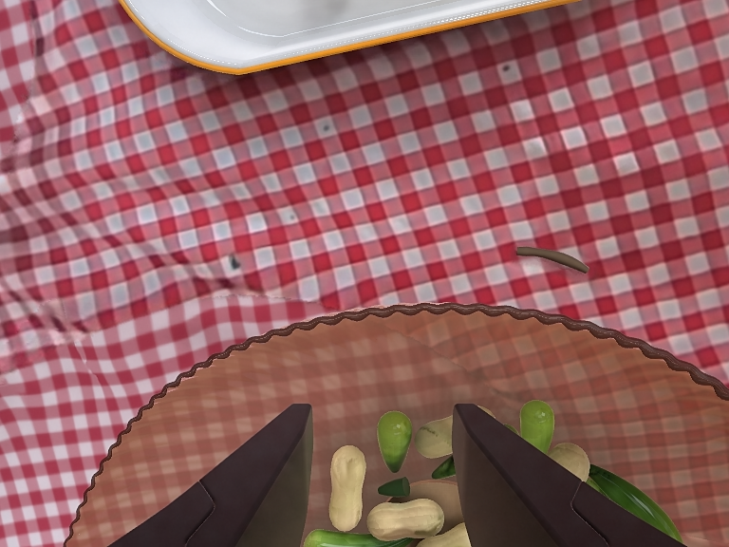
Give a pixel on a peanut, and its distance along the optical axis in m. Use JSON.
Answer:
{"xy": [397, 518], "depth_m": 0.233}

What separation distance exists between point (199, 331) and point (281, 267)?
5.3 centimetres

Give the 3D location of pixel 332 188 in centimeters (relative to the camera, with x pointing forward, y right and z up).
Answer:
(22.4, -1.3, 3.6)

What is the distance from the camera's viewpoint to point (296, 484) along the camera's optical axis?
91 millimetres

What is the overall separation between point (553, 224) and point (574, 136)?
0.035 metres

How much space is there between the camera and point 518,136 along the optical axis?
0.210m

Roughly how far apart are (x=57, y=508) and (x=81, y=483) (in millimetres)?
22

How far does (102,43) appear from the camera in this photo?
227mm

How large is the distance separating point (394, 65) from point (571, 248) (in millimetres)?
102

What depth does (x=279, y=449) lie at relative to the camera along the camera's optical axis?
0.284 feet

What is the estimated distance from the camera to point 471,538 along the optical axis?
95 mm

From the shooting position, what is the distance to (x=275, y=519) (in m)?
0.079

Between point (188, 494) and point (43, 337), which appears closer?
point (188, 494)

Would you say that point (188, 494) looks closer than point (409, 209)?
Yes

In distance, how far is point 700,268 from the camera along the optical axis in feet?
0.696

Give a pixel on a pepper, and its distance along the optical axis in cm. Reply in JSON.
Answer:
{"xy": [399, 424], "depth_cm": 21.7}

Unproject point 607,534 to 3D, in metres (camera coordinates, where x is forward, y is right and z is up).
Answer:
(0.064, 0.029, -0.031)

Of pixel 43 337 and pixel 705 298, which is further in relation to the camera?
pixel 43 337

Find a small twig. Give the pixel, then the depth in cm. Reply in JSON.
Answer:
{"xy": [549, 254], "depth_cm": 21.7}

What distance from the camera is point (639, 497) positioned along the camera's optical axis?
0.202 m
